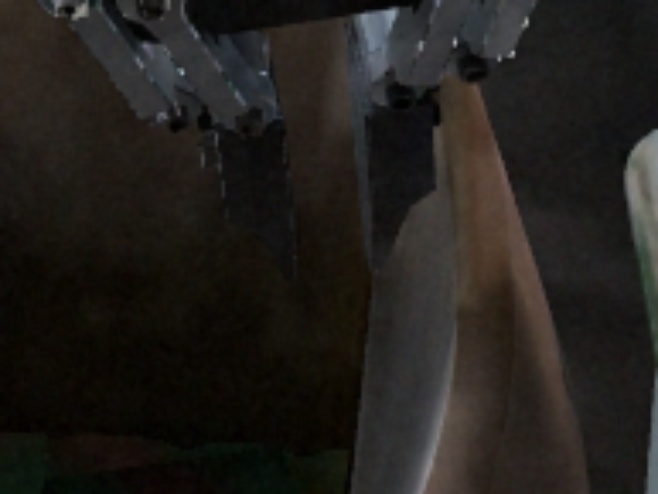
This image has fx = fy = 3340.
the spot at pixel 100,155 camera range (centimetres): 77.0
deeper object, the spot at pixel 226,83 vs the spot at pixel 540,393: spot at pixel 540,393
distance between the spot at pixel 281,178 and the spot at pixel 359,233 (centimetres): 20.4
farther one between the spot at pixel 86,86 and the spot at pixel 281,178: spot at pixel 86,86
the spot at pixel 540,393 to the spot at pixel 226,83 dist (centimetres): 17.4
depth at the spot at pixel 359,233 (centimetres): 78.7
